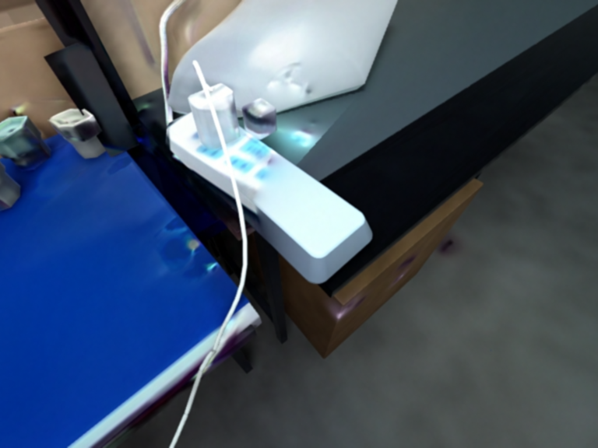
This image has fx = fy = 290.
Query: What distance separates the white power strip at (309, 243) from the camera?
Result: roughly 259 mm
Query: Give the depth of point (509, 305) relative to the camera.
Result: roughly 1040 mm
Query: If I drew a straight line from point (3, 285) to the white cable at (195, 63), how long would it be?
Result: roughly 286 mm
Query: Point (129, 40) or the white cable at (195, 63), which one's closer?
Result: the white cable at (195, 63)
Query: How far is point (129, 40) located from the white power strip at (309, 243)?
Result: roughly 417 mm
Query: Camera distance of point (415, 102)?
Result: roughly 454 mm
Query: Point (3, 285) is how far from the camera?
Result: roughly 271 mm
